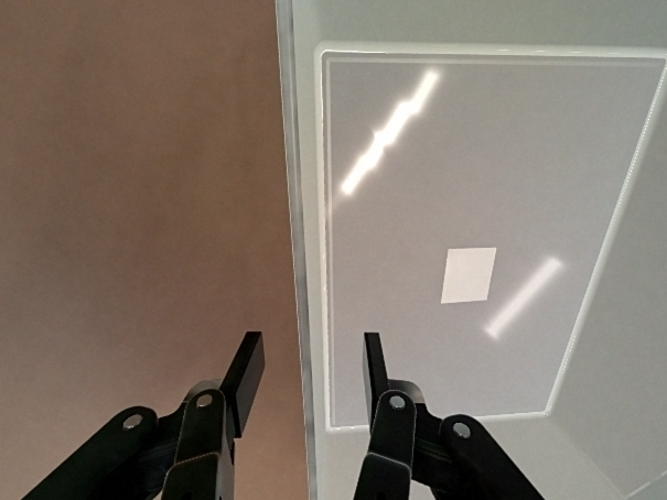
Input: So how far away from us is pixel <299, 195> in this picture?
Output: 83 mm.
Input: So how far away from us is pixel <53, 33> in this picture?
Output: 145 mm.
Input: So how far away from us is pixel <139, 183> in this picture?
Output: 172 mm.
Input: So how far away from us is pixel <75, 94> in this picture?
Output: 155 mm.
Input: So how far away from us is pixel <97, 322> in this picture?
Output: 200 mm.
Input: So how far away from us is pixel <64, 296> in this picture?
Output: 192 mm.
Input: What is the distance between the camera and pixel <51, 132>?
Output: 160 mm.
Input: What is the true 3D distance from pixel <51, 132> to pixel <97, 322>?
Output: 126 mm.
